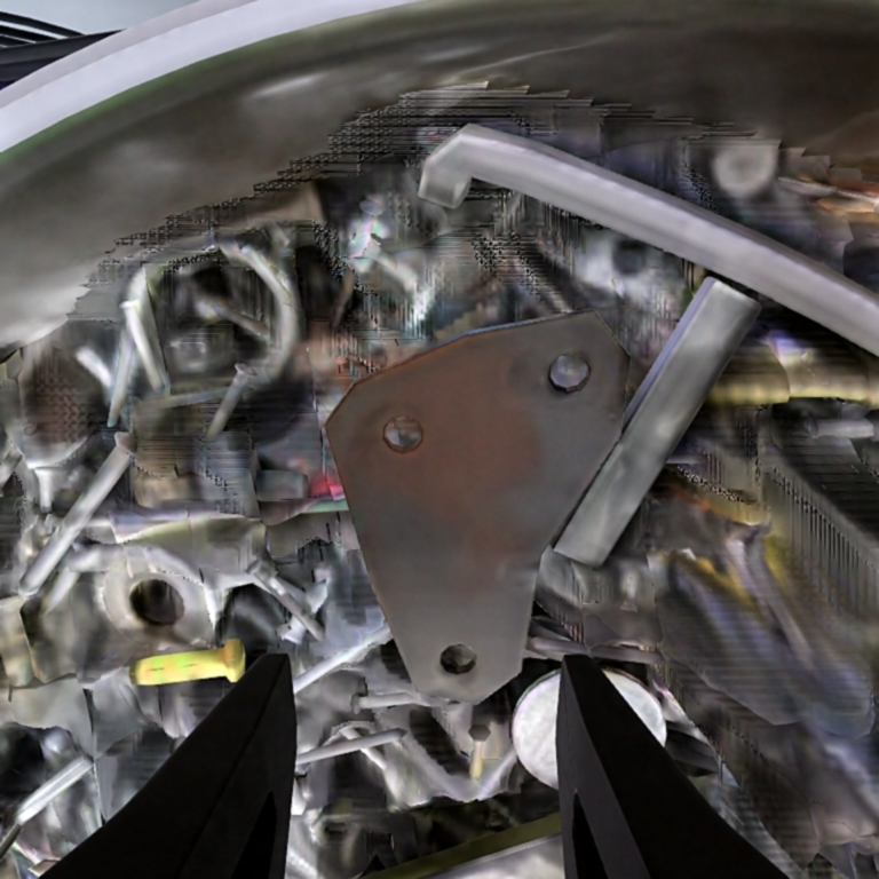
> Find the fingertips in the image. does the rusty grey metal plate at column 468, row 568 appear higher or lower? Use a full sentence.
The rusty grey metal plate at column 468, row 568 is higher in the image.
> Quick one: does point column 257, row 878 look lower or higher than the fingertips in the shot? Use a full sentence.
In the shot, point column 257, row 878 appears lower than the fingertips.
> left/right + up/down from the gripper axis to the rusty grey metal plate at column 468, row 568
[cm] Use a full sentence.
Lining up the fingers on the rusty grey metal plate at column 468, row 568 means moving them 0.5 cm right and 1.3 cm up.
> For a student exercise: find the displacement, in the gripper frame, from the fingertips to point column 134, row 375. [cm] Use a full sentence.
The move that takes the tool tip to point column 134, row 375, in its own frame, is 4.1 cm left, 2.3 cm up and 3.7 cm forward.
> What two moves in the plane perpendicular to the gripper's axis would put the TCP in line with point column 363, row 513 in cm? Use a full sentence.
The sideways and vertical offset from the gripper's axis to point column 363, row 513 is 0.7 cm left and 2.0 cm up.
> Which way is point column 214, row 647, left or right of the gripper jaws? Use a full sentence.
To reach point column 214, row 647, the hand has to go left.
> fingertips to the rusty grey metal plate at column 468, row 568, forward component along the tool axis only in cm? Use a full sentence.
The approach depth from the fingertips to the rusty grey metal plate at column 468, row 568 is about 0.7 cm.
